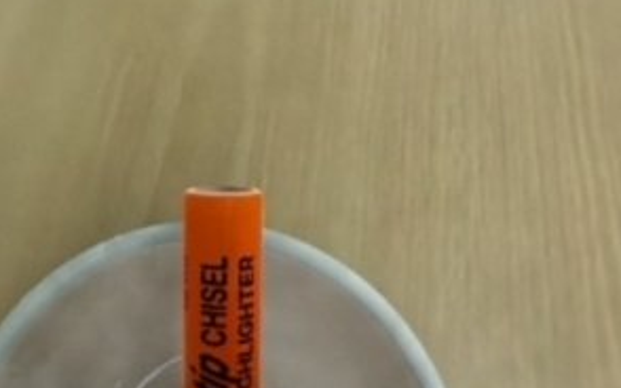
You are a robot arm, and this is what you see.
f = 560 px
Depth ordering question: point <106, 66> in front of point <594, 55> relative to the camera? True or false?
True.
Where along the depth axis is point <3, 302>, counting from the camera? Tell me briefly.
Measured from the camera, point <3, 302> is 195 millimetres away.
With point <393, 355> as zero, what's the depth of point <275, 152>? Tell me briefly.
Subtracting the depth of point <393, 355> from that of point <275, 152> gives 83 millimetres.
Find the depth of point <30, 11>. Tell me briefly.
The z-distance from the camera to point <30, 11> is 250 millimetres.
Work out how far point <484, 247> is from the camera's viewpoint. Tell me briefly.
In this image, the depth of point <484, 247> is roughly 243 millimetres.
Find the distance between point <3, 302> and point <275, 152>. Tell me briefly.
The real-world distance between point <3, 302> and point <275, 152> is approximately 127 millimetres.
